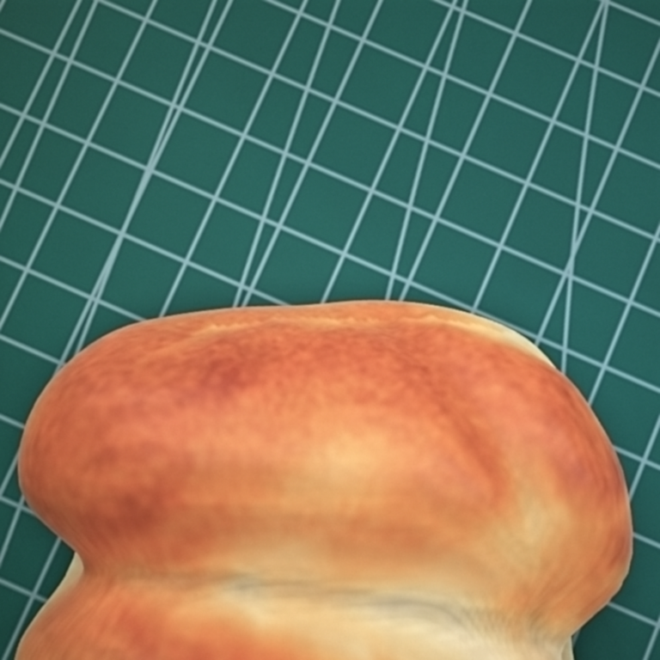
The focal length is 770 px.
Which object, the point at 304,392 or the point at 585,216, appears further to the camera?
the point at 585,216

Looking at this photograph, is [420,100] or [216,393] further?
[420,100]

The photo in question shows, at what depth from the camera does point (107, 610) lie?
64 millimetres

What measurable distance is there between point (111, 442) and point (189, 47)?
0.070 meters

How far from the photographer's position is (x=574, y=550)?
65 millimetres

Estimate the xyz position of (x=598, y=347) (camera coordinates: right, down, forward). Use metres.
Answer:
(0.038, 0.002, 0.108)

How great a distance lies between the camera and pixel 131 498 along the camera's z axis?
0.062 m

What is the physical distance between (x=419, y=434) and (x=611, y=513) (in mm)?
19

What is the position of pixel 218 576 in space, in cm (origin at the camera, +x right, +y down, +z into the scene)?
(-1.0, 2.1, 6.6)

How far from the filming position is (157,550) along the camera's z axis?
0.213 ft

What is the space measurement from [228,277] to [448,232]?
1.26 inches

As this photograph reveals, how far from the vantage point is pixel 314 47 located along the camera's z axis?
4.38 inches

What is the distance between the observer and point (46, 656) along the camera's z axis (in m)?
0.063

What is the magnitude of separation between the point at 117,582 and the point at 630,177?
0.088 m

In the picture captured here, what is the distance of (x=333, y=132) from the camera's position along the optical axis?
11.0 cm

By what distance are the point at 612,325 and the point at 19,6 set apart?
9.7cm

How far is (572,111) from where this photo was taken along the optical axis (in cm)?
11.1

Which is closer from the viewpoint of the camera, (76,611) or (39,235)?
(76,611)

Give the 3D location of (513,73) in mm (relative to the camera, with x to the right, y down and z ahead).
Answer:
(27, -37, 112)

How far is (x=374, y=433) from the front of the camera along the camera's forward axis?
0.062 m

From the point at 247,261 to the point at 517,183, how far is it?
40mm
